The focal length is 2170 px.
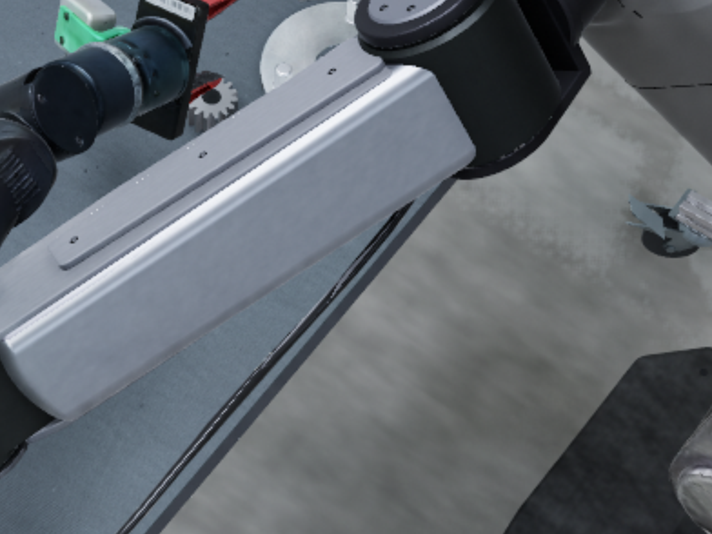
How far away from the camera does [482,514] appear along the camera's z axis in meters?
2.559

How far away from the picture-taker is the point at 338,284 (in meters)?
1.244

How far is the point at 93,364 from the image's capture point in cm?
119.6

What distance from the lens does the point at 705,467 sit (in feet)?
5.756

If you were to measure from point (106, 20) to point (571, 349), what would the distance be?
1230 millimetres

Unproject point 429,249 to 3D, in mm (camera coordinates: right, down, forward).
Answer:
(93, -22, 2743)

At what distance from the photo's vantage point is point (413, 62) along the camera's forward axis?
1.187 m

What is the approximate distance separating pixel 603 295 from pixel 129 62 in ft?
4.369

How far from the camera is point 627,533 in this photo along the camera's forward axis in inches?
87.01

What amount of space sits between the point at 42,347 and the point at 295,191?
16.2 cm

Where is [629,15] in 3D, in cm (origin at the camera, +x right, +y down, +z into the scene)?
(16.3, -15.0, 129.1)

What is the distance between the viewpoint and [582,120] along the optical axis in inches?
112.48

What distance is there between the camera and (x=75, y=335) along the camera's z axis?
3.886ft

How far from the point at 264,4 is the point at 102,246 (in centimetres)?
65.4

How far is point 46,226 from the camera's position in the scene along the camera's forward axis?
1.685 meters

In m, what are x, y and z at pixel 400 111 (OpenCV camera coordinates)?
(0.024, -0.085, 1.193)
